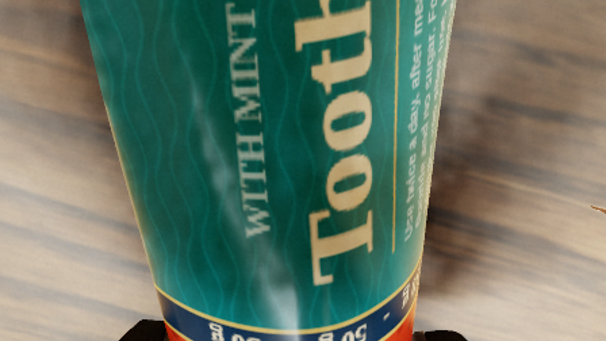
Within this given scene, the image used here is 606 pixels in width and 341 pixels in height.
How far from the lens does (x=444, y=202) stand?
102 mm

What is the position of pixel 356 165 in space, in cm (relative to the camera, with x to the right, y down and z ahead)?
(0.4, 0.0, 7.5)

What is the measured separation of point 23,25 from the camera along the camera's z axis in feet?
0.296

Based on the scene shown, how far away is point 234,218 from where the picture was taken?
75 mm

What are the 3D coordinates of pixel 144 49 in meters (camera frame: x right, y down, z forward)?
(-0.010, -0.008, 0.068)

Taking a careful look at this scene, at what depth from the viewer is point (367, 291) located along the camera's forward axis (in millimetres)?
81

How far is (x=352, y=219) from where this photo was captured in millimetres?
77

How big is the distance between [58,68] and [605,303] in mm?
60

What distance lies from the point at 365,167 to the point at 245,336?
17mm

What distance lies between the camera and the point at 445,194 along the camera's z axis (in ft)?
0.331

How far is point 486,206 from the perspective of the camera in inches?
4.01

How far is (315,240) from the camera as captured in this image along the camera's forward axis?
3.00 inches

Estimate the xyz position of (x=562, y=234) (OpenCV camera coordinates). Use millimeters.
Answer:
(25, 6, 104)

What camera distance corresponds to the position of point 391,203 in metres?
0.079

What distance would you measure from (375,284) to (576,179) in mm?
28
